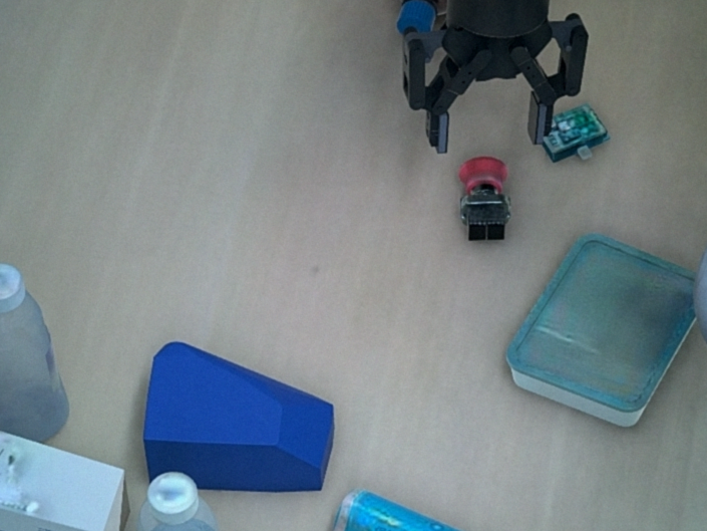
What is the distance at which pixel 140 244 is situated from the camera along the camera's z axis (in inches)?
87.14

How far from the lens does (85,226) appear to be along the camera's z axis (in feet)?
7.303

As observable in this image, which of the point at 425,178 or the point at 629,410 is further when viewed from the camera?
the point at 425,178

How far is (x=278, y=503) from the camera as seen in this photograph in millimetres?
2061

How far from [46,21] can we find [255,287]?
33.9cm

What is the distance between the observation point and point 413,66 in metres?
2.064

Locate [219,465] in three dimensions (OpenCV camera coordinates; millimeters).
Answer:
(-98, 146, 2042)

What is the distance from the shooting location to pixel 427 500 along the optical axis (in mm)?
2060

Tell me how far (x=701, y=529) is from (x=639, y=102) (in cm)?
41.3

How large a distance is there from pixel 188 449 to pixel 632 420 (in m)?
0.333

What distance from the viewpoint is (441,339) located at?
214.9 cm

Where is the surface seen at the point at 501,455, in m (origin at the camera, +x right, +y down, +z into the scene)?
(0.111, 0.141, 2.083)

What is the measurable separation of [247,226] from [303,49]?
0.632 ft

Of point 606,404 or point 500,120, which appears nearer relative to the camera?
point 606,404

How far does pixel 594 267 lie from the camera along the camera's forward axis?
2148 mm

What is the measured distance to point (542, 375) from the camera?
2083mm
